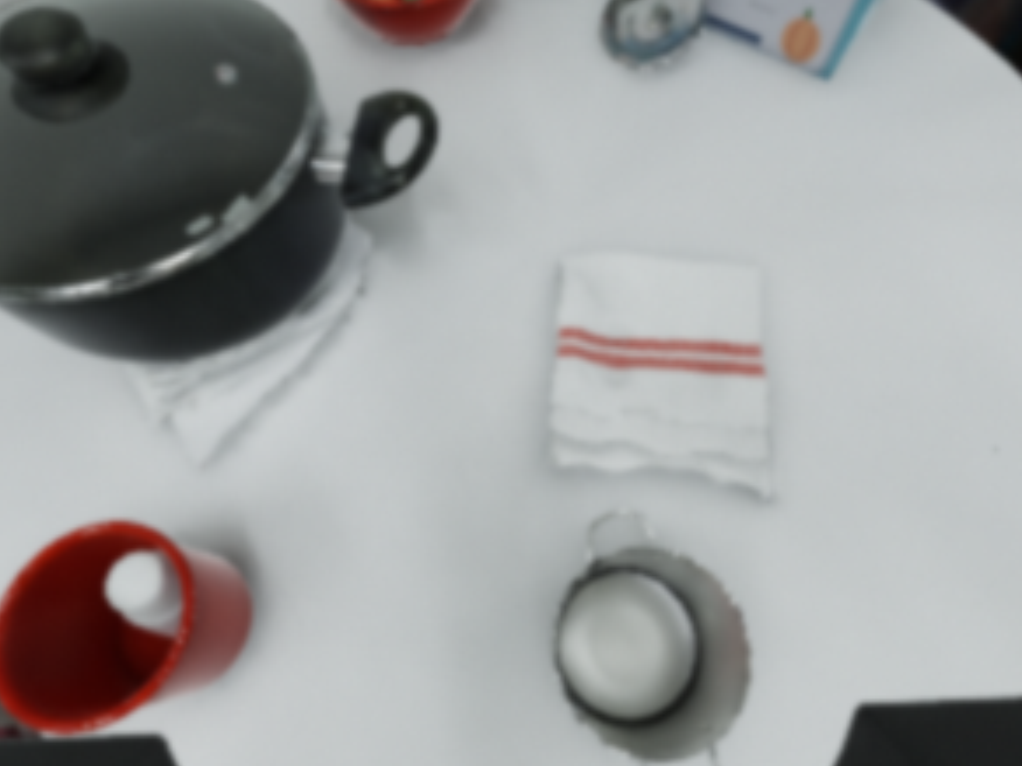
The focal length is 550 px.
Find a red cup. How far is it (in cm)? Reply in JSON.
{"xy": [99, 669], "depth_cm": 29.9}
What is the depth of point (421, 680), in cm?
31.9
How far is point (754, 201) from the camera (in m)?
0.444
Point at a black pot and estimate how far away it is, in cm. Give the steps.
Pixel: (131, 320)
Edges: (70, 346), (436, 127)
Size in the image = √((436 − 70)² + (346 − 127)²) = 427 px
Actual size ≈ 24.8 cm
Distance from the camera = focal length × actual size ÷ size in the image = 550 × 24.8 ÷ 427 = 31.9 cm
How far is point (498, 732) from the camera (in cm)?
31.0
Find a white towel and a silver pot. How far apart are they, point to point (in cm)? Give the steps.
White towel: at (680, 334), depth ≈ 38.0 cm
Silver pot: at (635, 617), depth ≈ 33.1 cm
Difference in the image plane ≈ 18.2 cm
Depth difference = 38.0 − 33.1 = 4.9 cm
Distance = √(difference in the image plane² + depth difference²) = √(18.2² + 4.9²) = 18.8 cm
